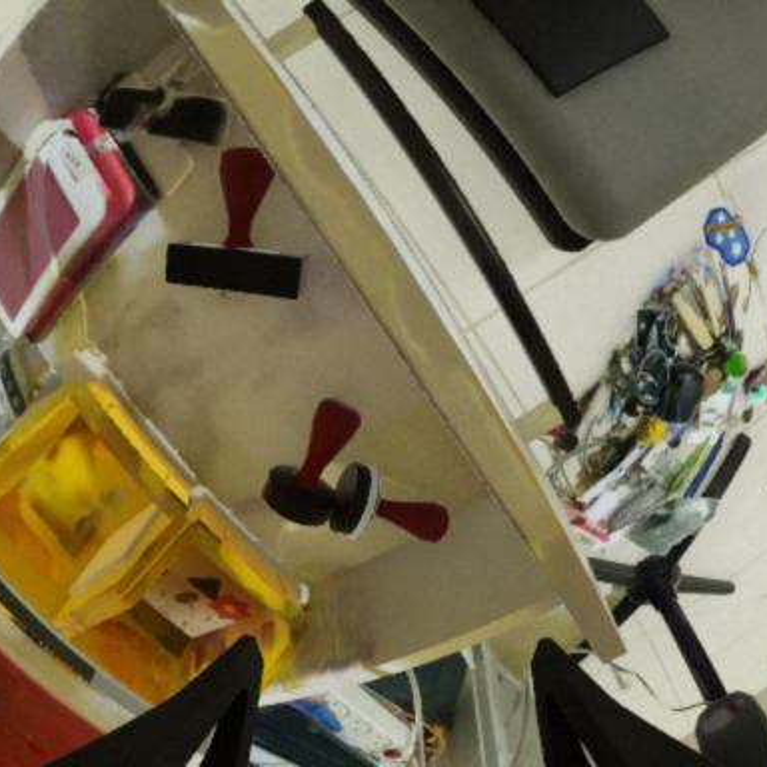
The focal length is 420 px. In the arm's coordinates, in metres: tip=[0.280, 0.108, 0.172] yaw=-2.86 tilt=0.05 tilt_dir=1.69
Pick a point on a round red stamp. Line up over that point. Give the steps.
Round red stamp: pixel (354, 498)
Going straight down, the gripper lands at: (404, 414)
Offset right in the image: about -0.025 m
Offset up in the image: about -0.030 m
Image right, in the arm's axes = (cos(yaw), sin(yaw)) = (cos(-2.86), sin(-2.86)) = (-0.961, -0.278)
Image up, in the arm's axes = (-sin(yaw), cos(yaw)) = (0.278, -0.961)
Move = offset right * image right + offset up * image up = -0.025 * (-0.961, -0.278) + (-0.030) * (0.278, -0.961) = (0.016, 0.036) m
Goal = tip + move = (0.280, 0.108) + (0.016, 0.036) = (0.296, 0.144) m
Distance to move = sqrt(0.016^2 + 0.036^2) = 0.039 m
Lined up before moving (within 0.02 m)? 0.039 >= 0.02, so no
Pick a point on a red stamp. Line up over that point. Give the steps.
Red stamp: pixel (252, 180)
Going straight down, the gripper lands at: (404, 414)
Offset right in the image: about -0.071 m
Offset up in the image: about 0.132 m
Image right, in the arm's axes = (cos(yaw), sin(yaw)) = (cos(-2.86), sin(-2.86)) = (-0.961, -0.278)
Image up, in the arm's axes = (-sin(yaw), cos(yaw)) = (0.278, -0.961)
Move = offset right * image right + offset up * image up = -0.071 * (-0.961, -0.278) + 0.132 * (0.278, -0.961) = (0.105, -0.107) m
Goal = tip + move = (0.280, 0.108) + (0.105, -0.107) = (0.385, 0.001) m
Distance to move = sqrt(0.105^2 + (-0.107)^2) = 0.150 m
Lined up before moving (within 0.02 m)? 0.150 >= 0.02, so no
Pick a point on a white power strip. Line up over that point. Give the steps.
White power strip: pixel (354, 704)
Going straight down, the gripper lands at: (404, 414)
Offset right in the image: about -0.061 m
Offset up in the image: about -0.400 m
Image right, in the arm's axes = (cos(yaw), sin(yaw)) = (cos(-2.86), sin(-2.86)) = (-0.961, -0.278)
Image up, in the arm's axes = (-sin(yaw), cos(yaw)) = (0.278, -0.961)
Move = offset right * image right + offset up * image up = -0.061 * (-0.961, -0.278) + (-0.400) * (0.278, -0.961) = (-0.053, 0.401) m
Goal = tip + move = (0.280, 0.108) + (-0.053, 0.401) = (0.227, 0.509) m
Distance to move = sqrt((-0.053)^2 + 0.401^2) = 0.404 m
Lined up before moving (within 0.02 m)? 0.404 >= 0.02, so no
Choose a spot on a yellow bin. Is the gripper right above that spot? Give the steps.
Yellow bin: pixel (76, 508)
Going straight down, the gripper lands at: (404, 414)
Offset right in the image: about -0.276 m
Offset up in the image: about -0.090 m
Image right, in the arm's axes = (cos(yaw), sin(yaw)) = (cos(-2.86), sin(-2.86)) = (-0.961, -0.278)
Image up, in the arm's axes = (-sin(yaw), cos(yaw)) = (0.278, -0.961)
Move = offset right * image right + offset up * image up = -0.276 * (-0.961, -0.278) + (-0.090) * (0.278, -0.961) = (0.240, 0.163) m
Goal = tip + move = (0.280, 0.108) + (0.240, 0.163) = (0.520, 0.271) m
Distance to move = sqrt(0.240^2 + 0.163^2) = 0.290 m
Lined up (within 0.02 m)? 0.290 >= 0.02, so no
